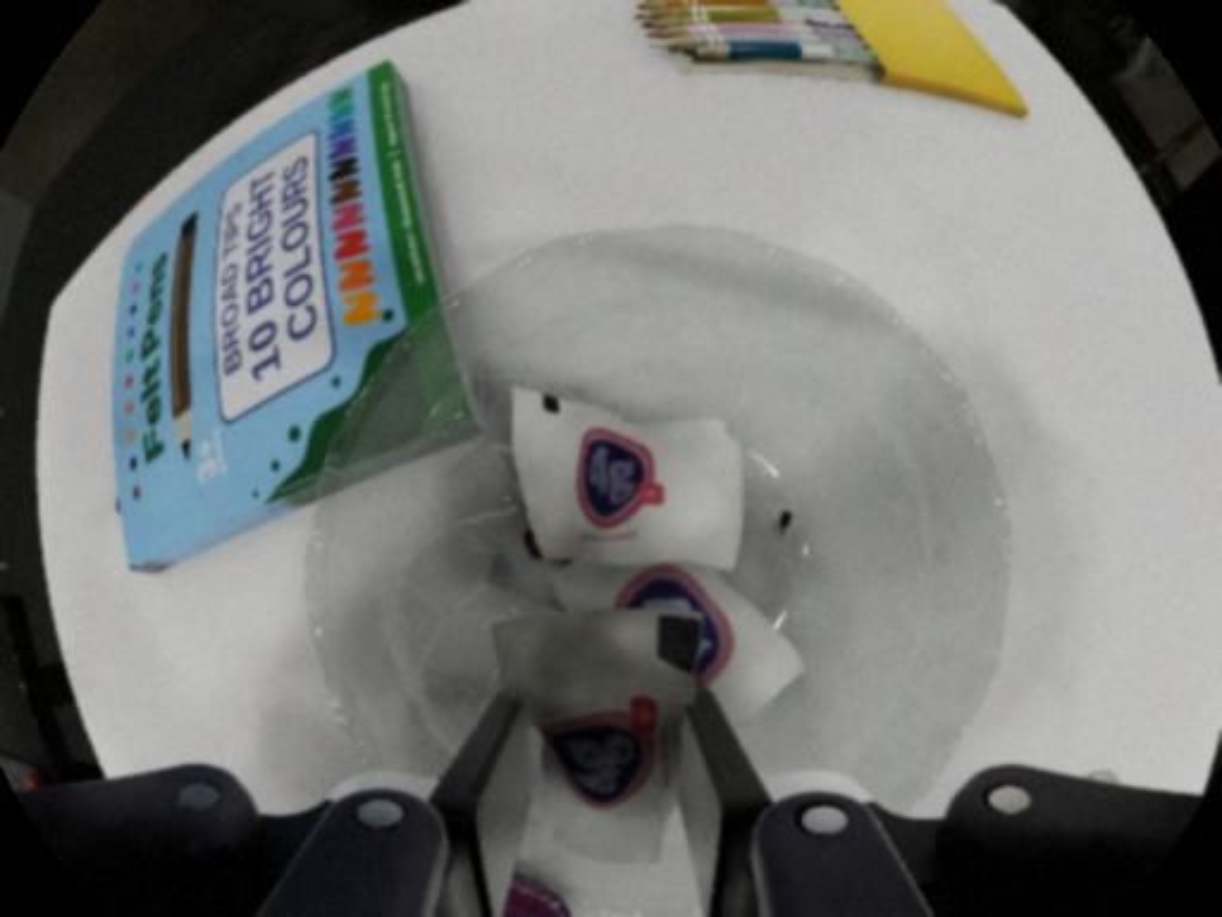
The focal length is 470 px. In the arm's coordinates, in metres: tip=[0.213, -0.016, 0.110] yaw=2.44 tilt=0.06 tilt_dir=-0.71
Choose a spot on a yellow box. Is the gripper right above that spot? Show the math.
Yellow box: at (917, 29)
Spot straight below the gripper: (611, 686)
Offset right in the picture ~ 0.147 m
Offset up in the picture ~ 0.259 m
Picture right, in the arm's axes = (cos(yaw), sin(yaw)) = (cos(2.44), sin(2.44)) = (-0.764, 0.645)
Picture up, in the arm's axes = (-sin(yaw), cos(yaw)) = (-0.645, -0.764)
Move = offset right * picture right + offset up * picture up = 0.147 * (-0.764, 0.645) + 0.259 * (-0.645, -0.764) = (-0.279, -0.103) m
New position = tip + move = (0.213, -0.016) + (-0.279, -0.103) = (-0.066, -0.119) m
Distance to move = sqrt((-0.279)**2 + (-0.103)**2) = 0.297 m
Lined up (within 0.02 m)? 0.297 >= 0.02, so no
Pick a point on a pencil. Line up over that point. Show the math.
Pencil: at (800, 27)
Spot straight below the gripper: (611, 686)
Offset right in the picture ~ 0.078 m
Offset up in the picture ~ 0.233 m
Picture right, in the arm's axes = (cos(yaw), sin(yaw)) = (cos(2.44), sin(2.44)) = (-0.764, 0.645)
Picture up, in the arm's axes = (-sin(yaw), cos(yaw)) = (-0.645, -0.764)
Move = offset right * picture right + offset up * picture up = 0.078 * (-0.764, 0.645) + 0.233 * (-0.645, -0.764) = (-0.210, -0.128) m
New position = tip + move = (0.213, -0.016) + (-0.210, -0.128) = (0.003, -0.144) m
Distance to move = sqrt((-0.210)**2 + (-0.128)**2) = 0.246 m
Lined up before the move (within 0.02 m)? 0.246 >= 0.02, so no
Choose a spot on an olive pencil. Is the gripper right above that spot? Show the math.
Olive pencil: at (669, 20)
Spot straight below the gripper: (611, 686)
Offset right in the picture ~ 0.023 m
Offset up in the picture ~ 0.229 m
Picture right, in the arm's axes = (cos(yaw), sin(yaw)) = (cos(2.44), sin(2.44)) = (-0.764, 0.645)
Picture up, in the arm's axes = (-sin(yaw), cos(yaw)) = (-0.645, -0.764)
Move = offset right * picture right + offset up * picture up = 0.023 * (-0.764, 0.645) + 0.229 * (-0.645, -0.764) = (-0.165, -0.160) m
New position = tip + move = (0.213, -0.016) + (-0.165, -0.160) = (0.048, -0.176) m
Distance to move = sqrt((-0.165)**2 + (-0.160)**2) = 0.230 m
Lined up (within 0.02 m)? 0.230 >= 0.02, so no
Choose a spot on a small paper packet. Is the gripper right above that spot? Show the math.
Small paper packet: at (631, 471)
Spot straight below the gripper: (611, 686)
Offset right in the picture ~ 0.004 m
Offset up in the picture ~ 0.049 m
Picture right, in the arm's axes = (cos(yaw), sin(yaw)) = (cos(2.44), sin(2.44)) = (-0.764, 0.645)
Picture up, in the arm's axes = (-sin(yaw), cos(yaw)) = (-0.645, -0.764)
Move = offset right * picture right + offset up * picture up = 0.004 * (-0.764, 0.645) + 0.049 * (-0.645, -0.764) = (-0.035, -0.035) m
New position = tip + move = (0.213, -0.016) + (-0.035, -0.035) = (0.178, -0.051) m
Distance to move = sqrt((-0.035)**2 + (-0.035)**2) = 0.049 m
Lined up (within 0.02 m)? 0.049 >= 0.02, so no
